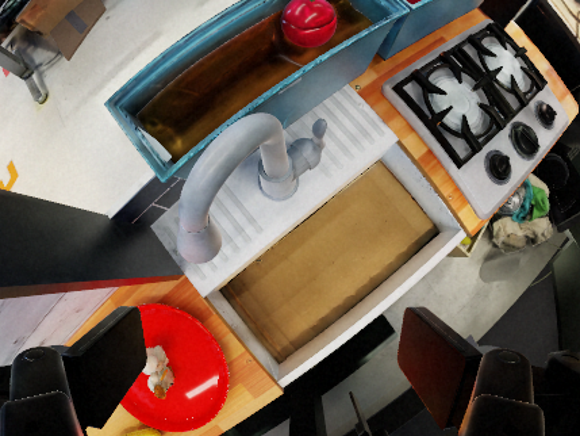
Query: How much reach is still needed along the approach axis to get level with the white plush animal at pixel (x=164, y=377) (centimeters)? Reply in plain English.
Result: 20.8 cm in the pointing direction.
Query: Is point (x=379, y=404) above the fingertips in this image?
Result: No.
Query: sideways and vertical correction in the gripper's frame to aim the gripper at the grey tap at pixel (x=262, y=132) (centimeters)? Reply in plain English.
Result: Move 0.6 cm left and 8.1 cm up.
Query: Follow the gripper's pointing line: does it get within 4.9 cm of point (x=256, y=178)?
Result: no
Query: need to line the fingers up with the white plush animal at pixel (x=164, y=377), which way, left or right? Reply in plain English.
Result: Left.
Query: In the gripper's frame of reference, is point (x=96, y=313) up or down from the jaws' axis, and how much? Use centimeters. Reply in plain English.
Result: Move 11.2 cm down.
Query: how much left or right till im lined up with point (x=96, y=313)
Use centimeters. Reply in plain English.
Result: 25.2 cm left, approximately.
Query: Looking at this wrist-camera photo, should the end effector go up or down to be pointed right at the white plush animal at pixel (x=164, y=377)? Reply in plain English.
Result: The answer is down.
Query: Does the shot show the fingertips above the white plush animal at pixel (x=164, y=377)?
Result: Yes.
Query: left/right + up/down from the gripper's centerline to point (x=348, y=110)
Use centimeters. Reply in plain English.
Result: Just 9.7 cm right and 15.7 cm up.
